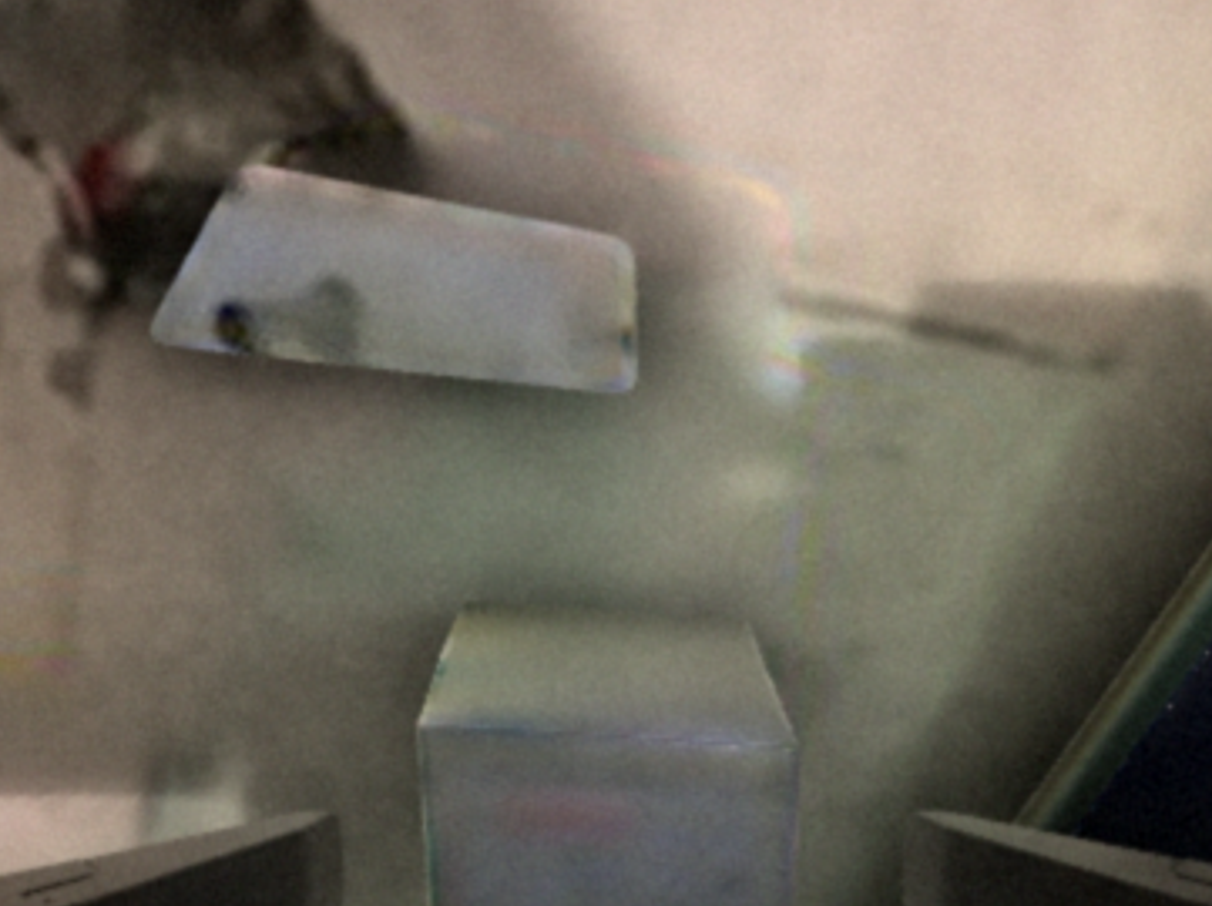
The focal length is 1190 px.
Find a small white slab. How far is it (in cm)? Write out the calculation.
Pixel: (317, 233)
Opposite edges: (188, 252), (634, 301)
Apparent size = √((634 - 188)² + (301 - 252)²) = 449 px
Physical size ≈ 4.8 cm
Depth = focal length · physical size / apparent size = 1190 · 4.8 / 449 = 12.7 cm
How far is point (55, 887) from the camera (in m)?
0.082
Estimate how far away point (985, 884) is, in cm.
10.5
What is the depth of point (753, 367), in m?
0.150
